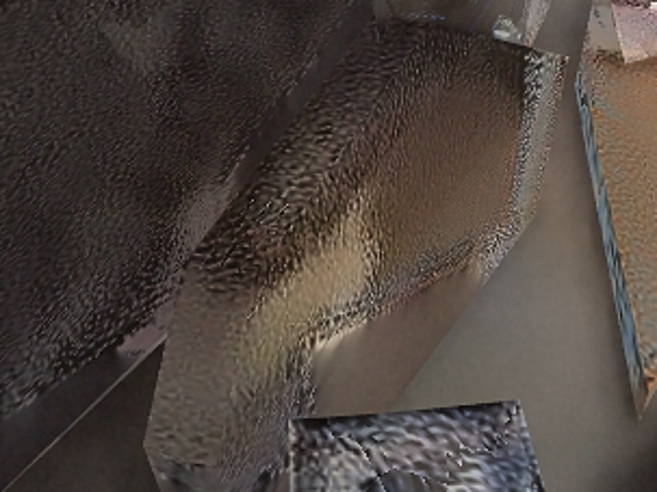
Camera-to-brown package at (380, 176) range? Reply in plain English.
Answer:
The brown package at (380, 176) sits about 0.45 m away.
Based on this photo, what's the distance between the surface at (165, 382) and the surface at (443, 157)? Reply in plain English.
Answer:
Just about 0.21 m.
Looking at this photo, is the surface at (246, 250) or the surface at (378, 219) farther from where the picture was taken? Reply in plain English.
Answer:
That's the surface at (378, 219).
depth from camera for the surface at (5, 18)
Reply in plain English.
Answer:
0.41 m.
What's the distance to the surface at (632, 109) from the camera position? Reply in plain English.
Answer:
Roughly 0.86 m from the viewpoint.
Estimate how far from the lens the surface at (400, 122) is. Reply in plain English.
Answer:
It's roughly 0.47 m from the lens.
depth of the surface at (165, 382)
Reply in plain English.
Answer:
Approximately 0.36 m.
